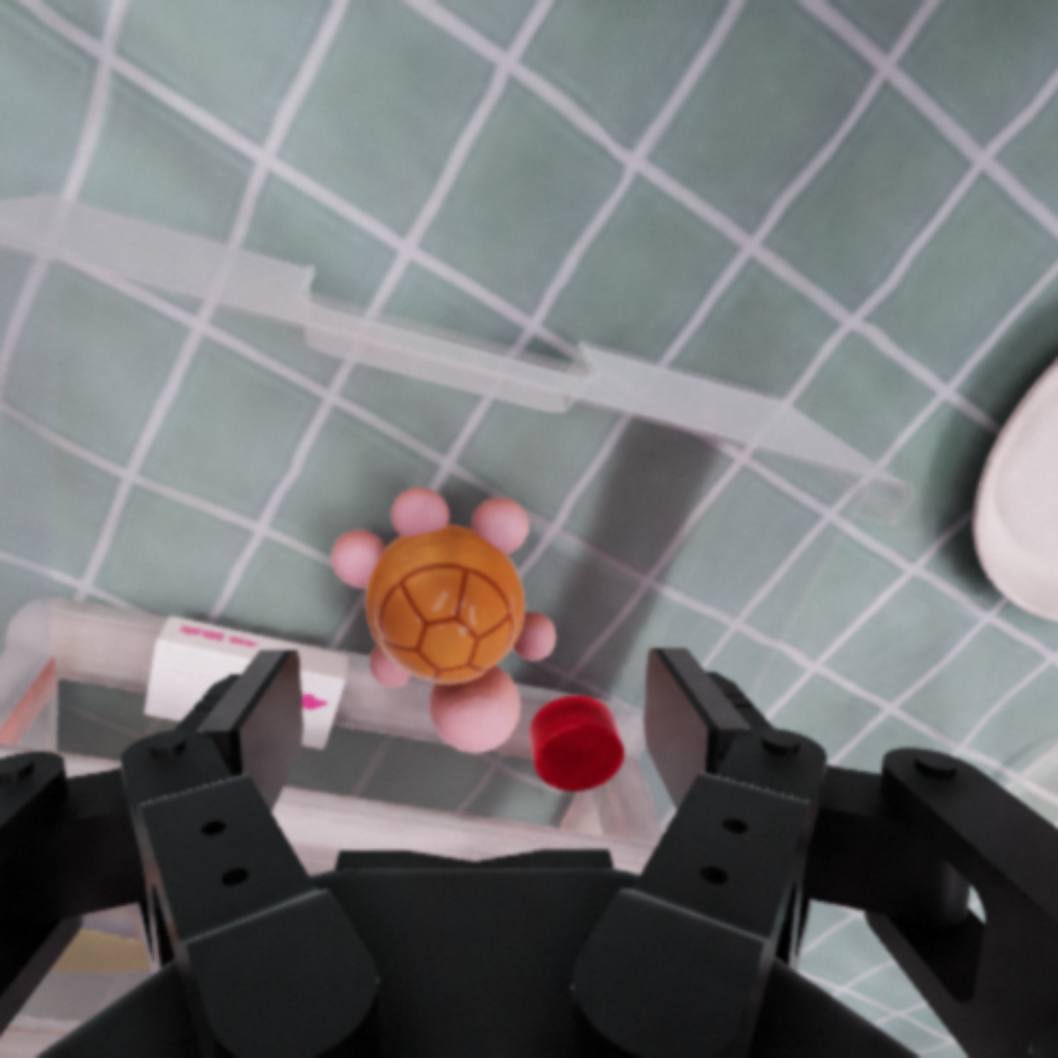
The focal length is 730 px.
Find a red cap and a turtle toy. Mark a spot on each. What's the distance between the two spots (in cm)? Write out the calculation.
Red cap: at (589, 743), depth ≈ 25.8 cm
Turtle toy: at (413, 585), depth ≈ 19.6 cm
Offset in the image plane ≈ 8.4 cm
Depth offset = 25.8 − 19.6 = 6.2 cm
Distance = √(offset in the image plane² + depth offset²) = √(8.4² + 6.2²) = 10.4 cm
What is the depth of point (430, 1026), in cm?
6.0
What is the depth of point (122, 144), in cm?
17.3
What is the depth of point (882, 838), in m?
0.095
